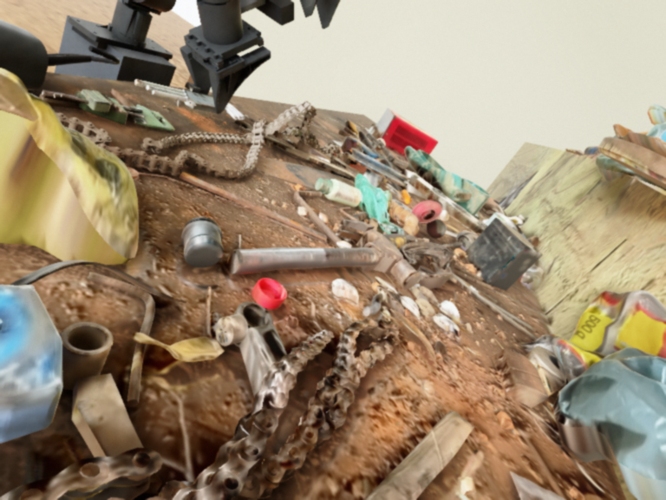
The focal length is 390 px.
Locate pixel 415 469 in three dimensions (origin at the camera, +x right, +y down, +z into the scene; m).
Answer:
(0.057, 0.150, 0.270)

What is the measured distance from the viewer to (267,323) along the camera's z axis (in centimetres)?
29.9

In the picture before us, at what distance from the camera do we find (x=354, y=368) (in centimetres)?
32.7

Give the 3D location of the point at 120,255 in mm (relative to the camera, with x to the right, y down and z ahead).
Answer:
(-155, 4, 288)

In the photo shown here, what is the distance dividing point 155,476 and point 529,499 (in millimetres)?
301

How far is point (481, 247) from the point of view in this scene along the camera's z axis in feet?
2.633

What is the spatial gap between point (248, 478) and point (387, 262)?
0.365 metres

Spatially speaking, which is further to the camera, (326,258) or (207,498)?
(326,258)

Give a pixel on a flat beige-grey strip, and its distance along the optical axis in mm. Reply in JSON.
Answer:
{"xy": [442, 436], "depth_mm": 311}

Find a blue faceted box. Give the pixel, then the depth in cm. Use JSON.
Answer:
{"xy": [24, 364], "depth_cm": 16.3}

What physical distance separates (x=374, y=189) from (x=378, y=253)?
228 millimetres

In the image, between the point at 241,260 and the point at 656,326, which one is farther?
the point at 656,326

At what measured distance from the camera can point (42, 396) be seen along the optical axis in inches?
6.36

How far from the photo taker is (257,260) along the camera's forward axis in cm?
36.7

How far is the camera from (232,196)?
0.482 metres

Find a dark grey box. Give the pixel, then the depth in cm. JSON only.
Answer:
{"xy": [508, 258], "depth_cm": 73.6}

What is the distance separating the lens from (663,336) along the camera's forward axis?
1.563ft

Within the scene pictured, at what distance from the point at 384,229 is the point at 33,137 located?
1.701 feet

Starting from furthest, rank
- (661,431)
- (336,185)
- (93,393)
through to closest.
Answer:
(336,185)
(661,431)
(93,393)

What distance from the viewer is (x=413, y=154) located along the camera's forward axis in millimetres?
1217
